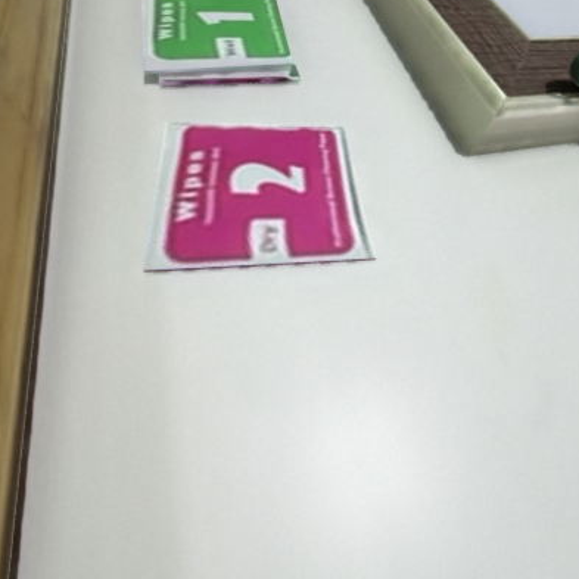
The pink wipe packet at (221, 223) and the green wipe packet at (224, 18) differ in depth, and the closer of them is the pink wipe packet.
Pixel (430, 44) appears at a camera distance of 0.086 meters.
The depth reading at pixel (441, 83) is 0.086 meters.
